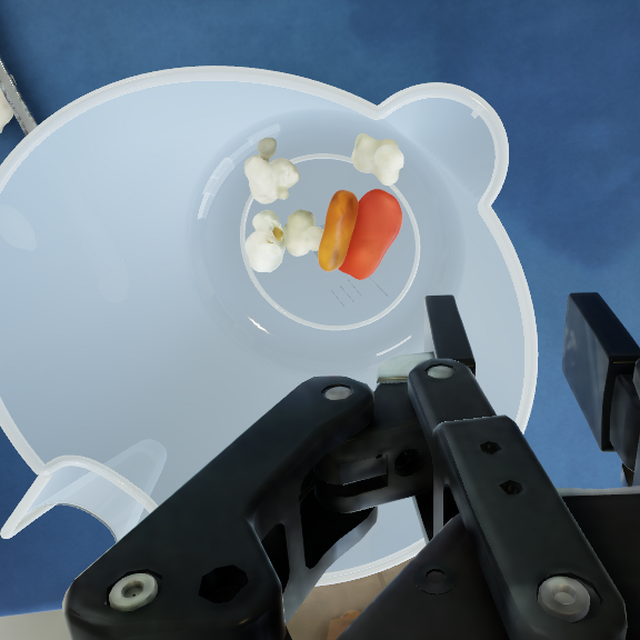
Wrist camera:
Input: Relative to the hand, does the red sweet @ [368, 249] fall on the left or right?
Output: Left.
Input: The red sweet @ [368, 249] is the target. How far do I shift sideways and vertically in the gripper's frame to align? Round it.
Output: 4 cm to the left, 1 cm down.
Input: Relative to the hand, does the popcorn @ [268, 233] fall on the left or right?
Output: Left.
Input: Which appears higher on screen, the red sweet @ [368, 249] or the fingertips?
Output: The red sweet @ [368, 249].
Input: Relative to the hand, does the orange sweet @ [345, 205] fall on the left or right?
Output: Left.
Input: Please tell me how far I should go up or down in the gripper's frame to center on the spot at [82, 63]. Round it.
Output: 5 cm up.
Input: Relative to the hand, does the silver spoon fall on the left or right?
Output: Left.
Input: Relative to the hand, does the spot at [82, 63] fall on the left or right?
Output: Left.
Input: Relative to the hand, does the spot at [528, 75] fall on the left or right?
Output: Right.
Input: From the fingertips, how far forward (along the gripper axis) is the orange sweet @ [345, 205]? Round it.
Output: 9 cm.
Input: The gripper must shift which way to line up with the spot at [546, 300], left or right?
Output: Right.
